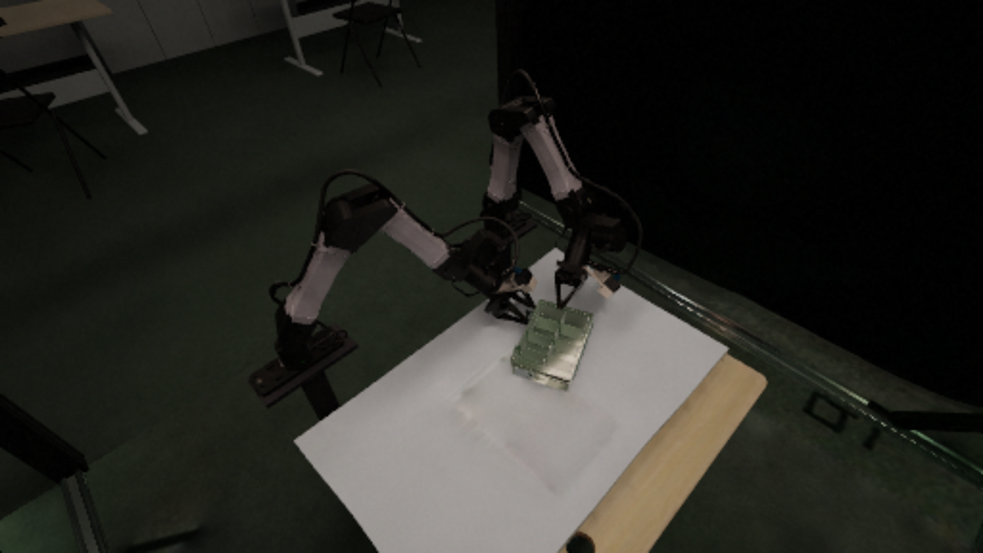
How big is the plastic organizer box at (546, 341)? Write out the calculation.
Actual span ≈ 13.7 cm
Edge pixels: (522, 334), (583, 353)
Span in the image = √((583 - 522)² + (353 - 334)²) = 64 px
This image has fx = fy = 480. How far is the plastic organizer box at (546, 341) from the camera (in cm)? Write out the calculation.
Depth = focal length × actual span / span in the image = 480 × 13.7 / 64 = 102.8 cm
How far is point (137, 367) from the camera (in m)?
1.884
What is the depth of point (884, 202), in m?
1.393
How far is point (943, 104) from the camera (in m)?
1.216
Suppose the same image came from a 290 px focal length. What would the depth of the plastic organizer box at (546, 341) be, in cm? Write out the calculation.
Depth = focal length × actual span / span in the image = 290 × 13.7 / 64 = 62.1 cm
